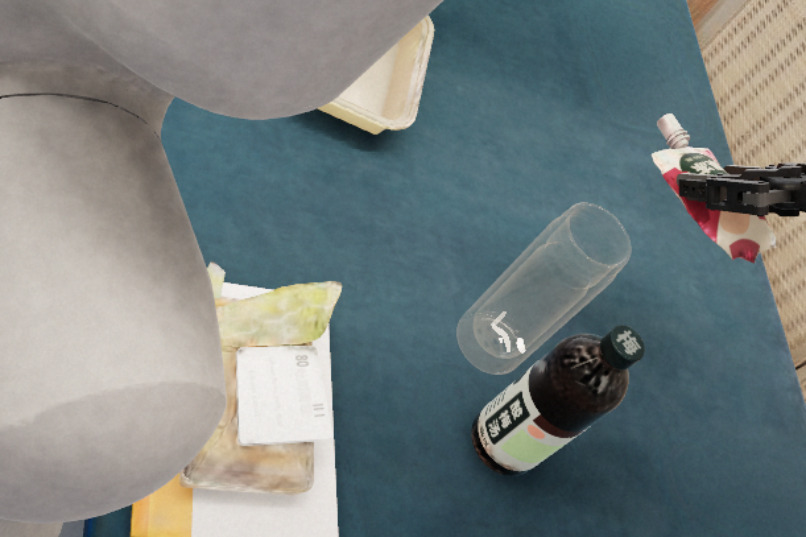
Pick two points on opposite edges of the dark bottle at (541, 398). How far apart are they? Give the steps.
Actual size ≈ 6.4 cm
Opposite edges: (522, 373), (572, 439)
Size in the image = √((572 − 522)² + (439 − 373)²) = 83 px
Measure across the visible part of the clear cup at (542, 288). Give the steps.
Actual size ≈ 6.6 cm
Opposite edges: (514, 261), (571, 317)
Size in the image = √((571 − 514)² + (317 − 261)²) = 80 px
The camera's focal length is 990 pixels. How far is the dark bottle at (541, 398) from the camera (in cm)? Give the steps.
Distance from the camera = focal length × actual size ÷ size in the image = 990 × 6.4 ÷ 83 = 76.3 cm
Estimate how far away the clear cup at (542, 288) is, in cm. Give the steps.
Distance from the camera = focal length × actual size ÷ size in the image = 990 × 6.6 ÷ 80 = 81.7 cm
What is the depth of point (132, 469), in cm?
32.1
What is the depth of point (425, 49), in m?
1.010
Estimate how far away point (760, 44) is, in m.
1.398
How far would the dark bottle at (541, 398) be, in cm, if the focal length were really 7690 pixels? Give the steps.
Distance from the camera = focal length × actual size ÷ size in the image = 7690 × 6.4 ÷ 83 = 593.0 cm
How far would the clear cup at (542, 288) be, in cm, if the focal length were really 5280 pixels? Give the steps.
Distance from the camera = focal length × actual size ÷ size in the image = 5280 × 6.6 ÷ 80 = 435.6 cm
